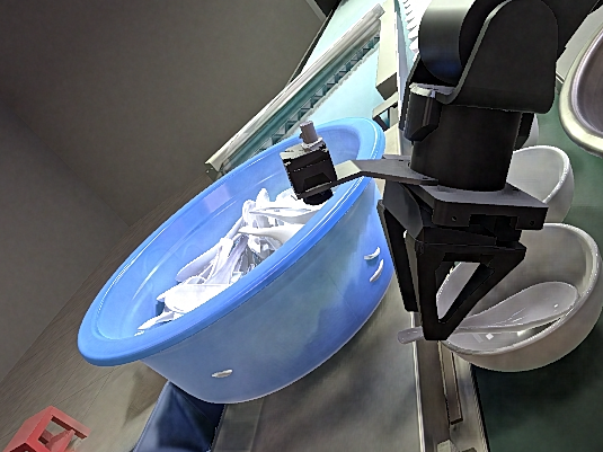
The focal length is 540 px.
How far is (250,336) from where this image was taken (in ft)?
1.301

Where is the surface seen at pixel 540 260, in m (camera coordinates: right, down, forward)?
(0.173, 0.025, 0.391)

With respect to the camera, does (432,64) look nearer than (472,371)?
Yes

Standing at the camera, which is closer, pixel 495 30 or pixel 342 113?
pixel 495 30

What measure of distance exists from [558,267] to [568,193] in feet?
0.212

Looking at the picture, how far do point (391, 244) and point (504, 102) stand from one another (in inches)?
4.66

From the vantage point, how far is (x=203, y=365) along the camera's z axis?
41.5 cm

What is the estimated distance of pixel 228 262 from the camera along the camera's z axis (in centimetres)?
54.2

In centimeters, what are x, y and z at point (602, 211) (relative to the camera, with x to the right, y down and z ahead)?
(23.9, -1.2, 42.7)

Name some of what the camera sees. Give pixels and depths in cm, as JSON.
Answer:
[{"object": "white spoon", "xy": [555, 295], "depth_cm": 37.2}]

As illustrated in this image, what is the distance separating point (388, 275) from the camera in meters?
0.458

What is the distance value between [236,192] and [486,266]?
0.380 meters

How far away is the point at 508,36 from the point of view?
262 mm

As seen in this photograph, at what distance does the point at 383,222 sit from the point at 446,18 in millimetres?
131

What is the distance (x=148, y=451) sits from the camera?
1.604m

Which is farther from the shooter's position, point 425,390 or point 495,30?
point 425,390

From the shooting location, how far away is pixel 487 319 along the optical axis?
1.219 ft

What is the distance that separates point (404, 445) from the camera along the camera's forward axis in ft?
1.079
